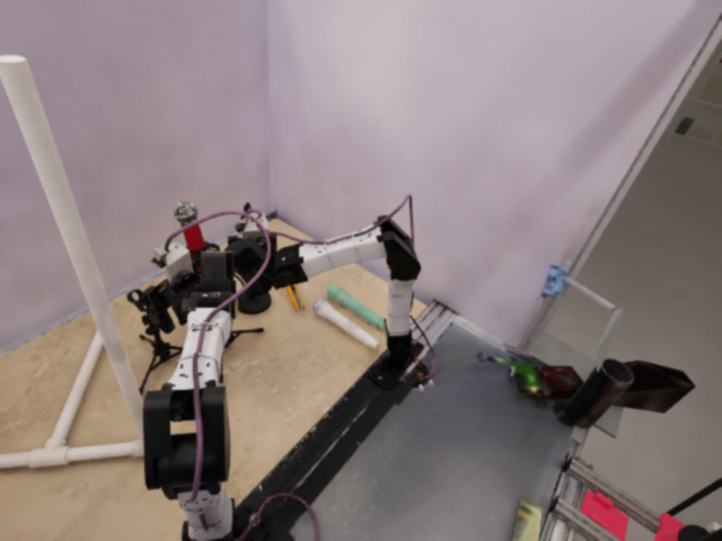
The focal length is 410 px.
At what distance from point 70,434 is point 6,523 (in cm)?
17.6

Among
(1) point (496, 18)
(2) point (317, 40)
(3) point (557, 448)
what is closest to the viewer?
(1) point (496, 18)

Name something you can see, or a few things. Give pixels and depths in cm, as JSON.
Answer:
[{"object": "black stand", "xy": [164, 347], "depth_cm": 101.3}, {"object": "black cylinder", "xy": [581, 404], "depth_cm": 103.0}, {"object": "green bottle", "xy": [519, 374], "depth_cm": 111.9}, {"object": "white pipe stand", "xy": [87, 269], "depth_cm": 55.8}, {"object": "mint green microphone", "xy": [361, 309], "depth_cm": 125.3}, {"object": "pale green box", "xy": [527, 524], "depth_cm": 85.0}]

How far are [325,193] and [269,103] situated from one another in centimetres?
35.1

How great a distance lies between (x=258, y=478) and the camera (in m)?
0.87

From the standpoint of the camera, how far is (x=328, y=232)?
59.52 inches

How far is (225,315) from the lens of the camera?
0.65 metres

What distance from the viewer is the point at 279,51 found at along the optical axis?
1251 mm

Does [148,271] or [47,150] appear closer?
[47,150]

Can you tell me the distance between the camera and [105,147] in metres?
1.02

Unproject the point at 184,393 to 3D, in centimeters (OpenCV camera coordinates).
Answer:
(-21.9, 15.3, 50.7)

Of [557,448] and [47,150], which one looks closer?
[47,150]

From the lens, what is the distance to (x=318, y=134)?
1319 millimetres

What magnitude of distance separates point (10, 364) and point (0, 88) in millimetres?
634

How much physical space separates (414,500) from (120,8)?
4.113 feet

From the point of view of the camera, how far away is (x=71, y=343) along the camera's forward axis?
1.06m

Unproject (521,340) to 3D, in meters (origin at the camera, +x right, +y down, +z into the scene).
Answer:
(0.492, 0.216, 1.252)

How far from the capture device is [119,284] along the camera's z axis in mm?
1239
